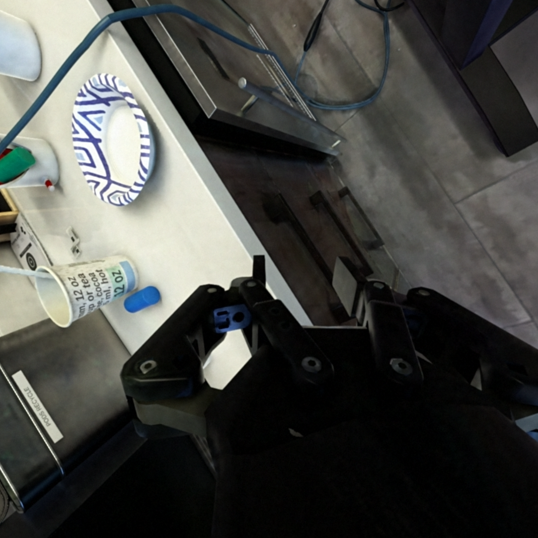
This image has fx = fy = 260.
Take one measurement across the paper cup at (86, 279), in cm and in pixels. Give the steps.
Real span ~ 7.4 cm
Opposite edges: (84, 260), (91, 311)
Span in pixels = sqrt((91 - 84)**2 + (311 - 260)**2) = 51 px
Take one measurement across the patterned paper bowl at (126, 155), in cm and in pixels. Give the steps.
Real span ~ 14.7 cm
Opposite edges: (85, 83), (138, 194)
Span in pixels = sqrt((138 - 85)**2 + (194 - 83)**2) = 123 px
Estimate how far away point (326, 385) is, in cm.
7.0
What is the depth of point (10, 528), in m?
0.34
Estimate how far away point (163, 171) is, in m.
0.34
